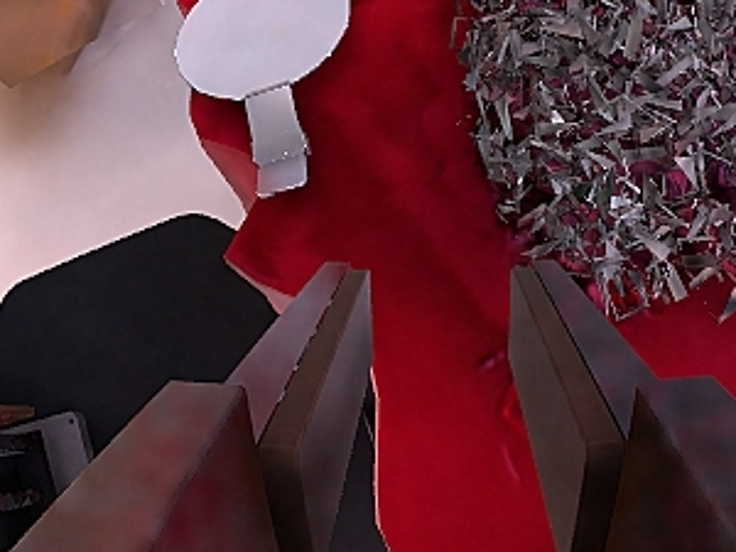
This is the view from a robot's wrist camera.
<question>Which has more distance from the camera: the lid disc at (224, 57) or point (114, 327)?</question>
<answer>point (114, 327)</answer>
<question>Which has more distance from the camera: point (99, 327) or point (587, 452)?</question>
<answer>point (99, 327)</answer>
<question>Which has more distance from the camera: point (222, 18) or point (192, 295)?</question>
<answer>point (192, 295)</answer>
<question>Which has more distance from the camera: point (653, 244) or point (565, 528)?</question>
<answer>point (653, 244)</answer>
<question>Calculate the distance from the lid disc at (224, 57) to point (192, 295). [millimetres] Digits only.</question>
<answer>461</answer>
<question>distance point (114, 327) and point (565, 528)
[millimetres] Digits only.</question>
<answer>630</answer>
